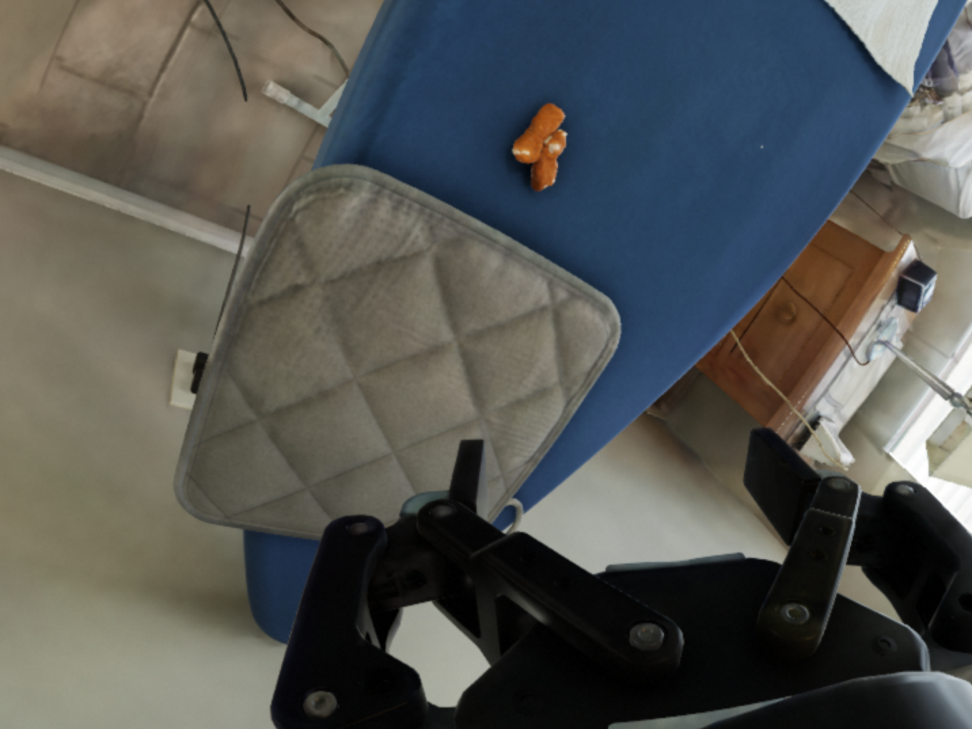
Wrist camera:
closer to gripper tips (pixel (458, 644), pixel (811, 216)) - Pixel (811, 216).
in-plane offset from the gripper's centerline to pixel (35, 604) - 38.2 cm left and 14.5 cm down.
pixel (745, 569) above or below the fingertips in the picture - Below.
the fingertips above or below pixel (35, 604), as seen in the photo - Above.
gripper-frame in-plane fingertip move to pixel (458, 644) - 9.8 cm left and 32.9 cm down.
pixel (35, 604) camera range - 23.1 cm.
